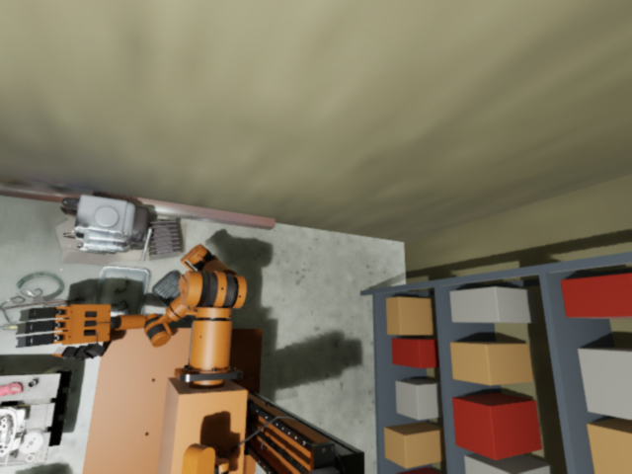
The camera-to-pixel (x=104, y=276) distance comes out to 1.60 m.
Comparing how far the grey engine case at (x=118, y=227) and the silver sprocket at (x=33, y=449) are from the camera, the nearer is the silver sprocket.
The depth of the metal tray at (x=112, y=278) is 1.62 m.
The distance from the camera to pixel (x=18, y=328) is 1.03 m.
